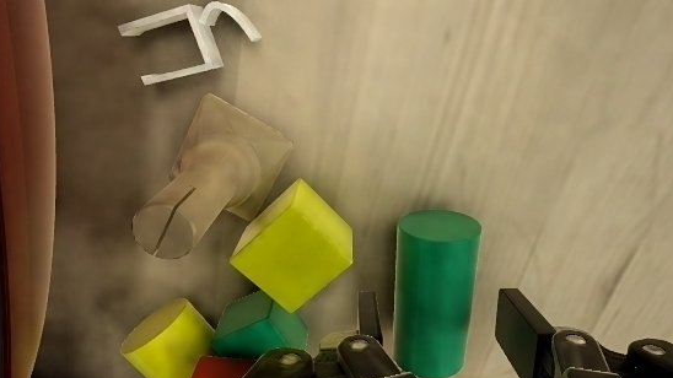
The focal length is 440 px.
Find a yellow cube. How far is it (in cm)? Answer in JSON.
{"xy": [274, 257], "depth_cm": 14.4}
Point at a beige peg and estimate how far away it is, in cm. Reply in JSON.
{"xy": [226, 141], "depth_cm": 13.5}
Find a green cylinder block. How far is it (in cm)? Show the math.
Pixel: (436, 284)
Endpoints: (395, 290), (472, 298)
Apparent size = √((472 - 395)² + (298 - 290)²) = 77 px
True size ≈ 2.8 cm
Distance from the camera = focal length · true size / apparent size = 440 · 2.8 / 77 = 16.0 cm
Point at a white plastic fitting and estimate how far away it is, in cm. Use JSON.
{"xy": [206, 44], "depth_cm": 13.3}
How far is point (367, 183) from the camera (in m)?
0.17
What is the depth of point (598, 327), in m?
0.20
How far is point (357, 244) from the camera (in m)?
0.18
